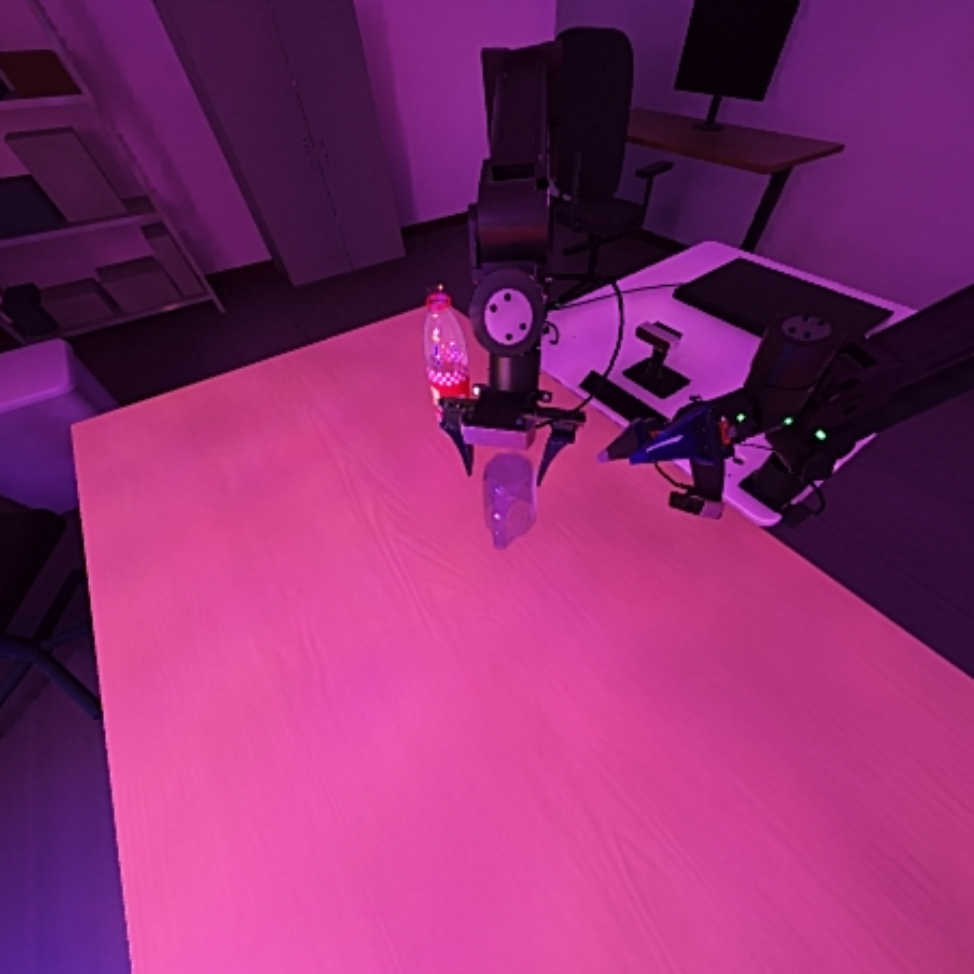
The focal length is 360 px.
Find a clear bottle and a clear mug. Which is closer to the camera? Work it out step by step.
Clear bottle: at (451, 345), depth ≈ 49.3 cm
Clear mug: at (501, 518), depth ≈ 43.7 cm
Depths: 43.7 < 49.3
Answer: clear mug
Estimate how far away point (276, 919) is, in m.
0.30
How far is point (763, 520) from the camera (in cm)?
53.0
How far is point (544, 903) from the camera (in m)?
0.31
